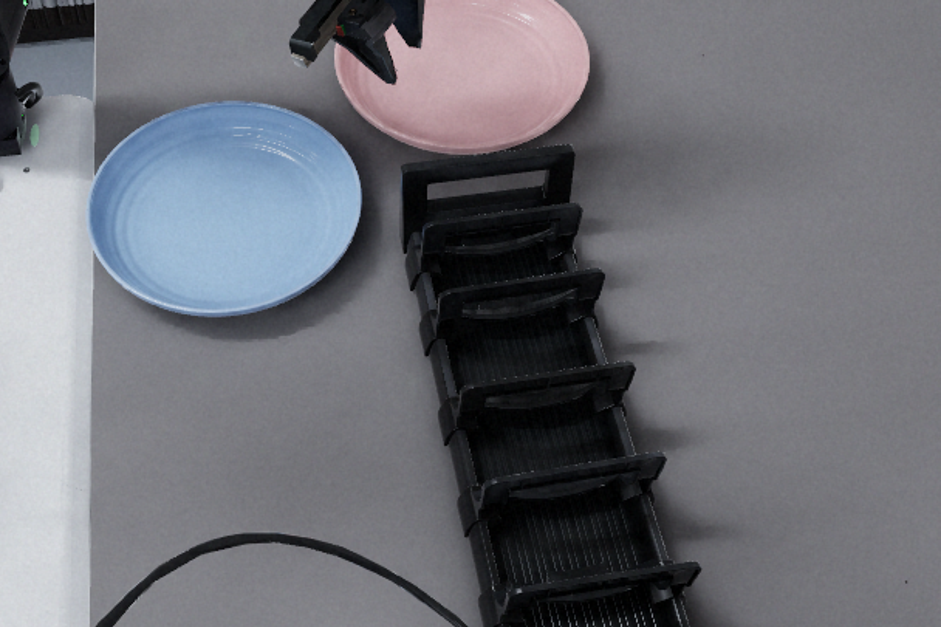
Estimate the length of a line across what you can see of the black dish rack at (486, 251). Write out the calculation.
Actual size ≈ 11.7 cm
Edges: (442, 439), (623, 400)
Size in pixels = √((623 − 442)² + (439 − 400)²) = 185 px
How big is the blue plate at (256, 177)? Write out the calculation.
Actual size ≈ 19.9 cm
Edges: (87, 222), (361, 195)
Size in pixels = √((361 − 87)² + (222 − 195)²) = 275 px
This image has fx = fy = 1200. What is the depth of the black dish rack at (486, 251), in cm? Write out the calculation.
Distance from the camera = focal length × actual size / size in pixels = 1200 × 11.7 / 185 = 75.9 cm
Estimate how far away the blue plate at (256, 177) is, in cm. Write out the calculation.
Distance from the camera = focal length × actual size / size in pixels = 1200 × 19.9 / 275 = 86.8 cm
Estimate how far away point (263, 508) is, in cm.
75.1
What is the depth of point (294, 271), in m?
0.849
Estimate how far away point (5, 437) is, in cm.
78.0
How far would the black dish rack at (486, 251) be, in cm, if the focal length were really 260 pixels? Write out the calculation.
Distance from the camera = focal length × actual size / size in pixels = 260 × 11.7 / 185 = 16.4 cm
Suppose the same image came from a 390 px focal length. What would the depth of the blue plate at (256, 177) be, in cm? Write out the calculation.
Distance from the camera = focal length × actual size / size in pixels = 390 × 19.9 / 275 = 28.2 cm
